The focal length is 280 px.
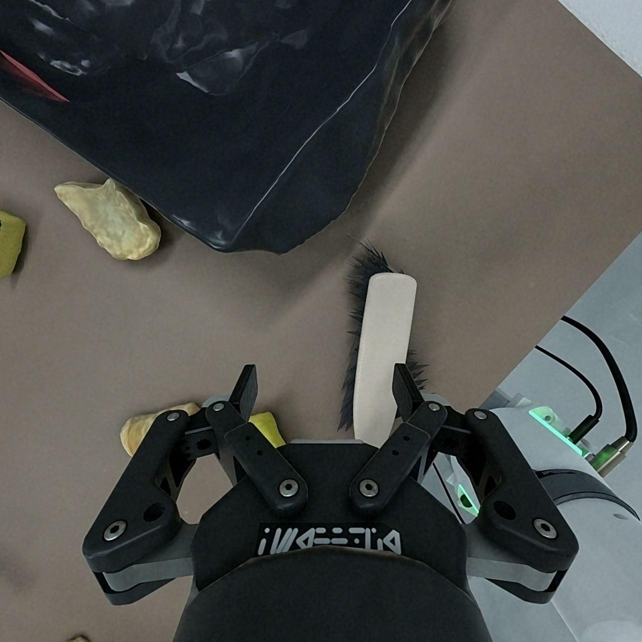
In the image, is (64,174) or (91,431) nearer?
(64,174)

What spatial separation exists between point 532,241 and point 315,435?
28.2cm

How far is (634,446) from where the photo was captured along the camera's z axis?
0.635 metres

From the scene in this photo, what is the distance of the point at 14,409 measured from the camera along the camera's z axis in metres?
0.304

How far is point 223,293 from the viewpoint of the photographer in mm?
273

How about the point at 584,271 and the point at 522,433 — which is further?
the point at 522,433

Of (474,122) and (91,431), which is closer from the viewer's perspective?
(474,122)

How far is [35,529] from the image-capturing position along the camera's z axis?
0.339 metres

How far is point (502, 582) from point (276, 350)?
0.744 feet

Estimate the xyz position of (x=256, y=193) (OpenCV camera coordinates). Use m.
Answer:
(-0.036, -0.070, 0.156)

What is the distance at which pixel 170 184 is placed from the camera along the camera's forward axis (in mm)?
164

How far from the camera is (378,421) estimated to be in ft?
0.787

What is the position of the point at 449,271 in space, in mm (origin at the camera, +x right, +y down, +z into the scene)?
(119, -46, 264)

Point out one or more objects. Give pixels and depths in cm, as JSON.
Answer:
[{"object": "cream food chunk", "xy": [103, 211], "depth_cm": 23.6}, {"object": "hand brush", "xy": [390, 321], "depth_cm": 22.2}]

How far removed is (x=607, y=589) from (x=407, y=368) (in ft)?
0.804

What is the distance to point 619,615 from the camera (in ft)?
0.661

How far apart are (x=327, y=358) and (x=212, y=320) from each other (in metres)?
0.119

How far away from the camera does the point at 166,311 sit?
0.278 m
